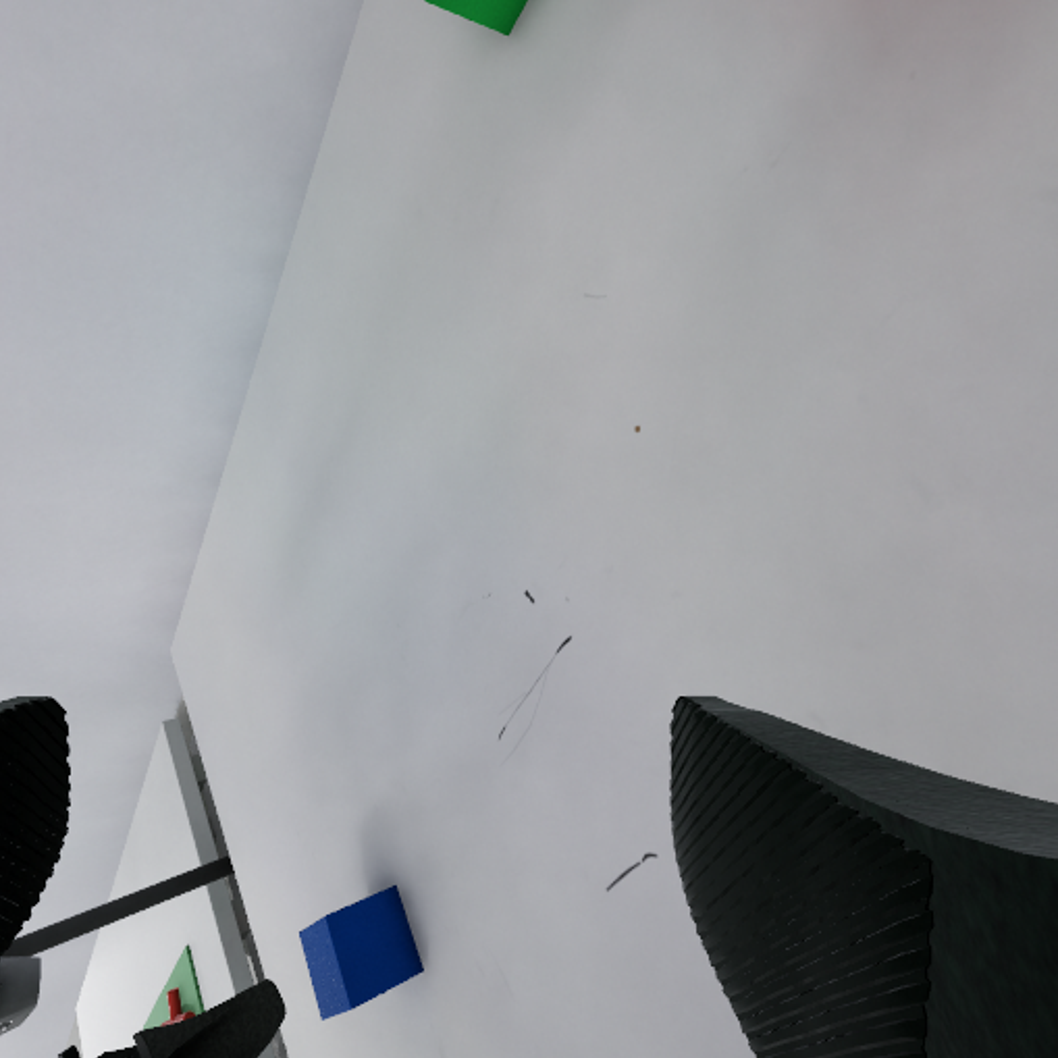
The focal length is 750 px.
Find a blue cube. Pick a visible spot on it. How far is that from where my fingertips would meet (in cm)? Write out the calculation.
Where the fingertips would meet: pixel (368, 790), depth ≈ 9.3 cm
Blue cube: pixel (356, 963), depth ≈ 43.1 cm
Ahead = object depth - fingertip depth = 43.1 - 9.3 = 33.8 cm
Right of the fingertips ≈ -5.0 cm
Down from the fingertips ≈ 24.7 cm
Straight-line distance = √(ahead² + right² + down²) = √(33.8² + (-5.0)² + 24.7²) = 42.2 cm
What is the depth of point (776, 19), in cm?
25.2
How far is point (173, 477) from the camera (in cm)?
67.0
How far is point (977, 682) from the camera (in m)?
0.21
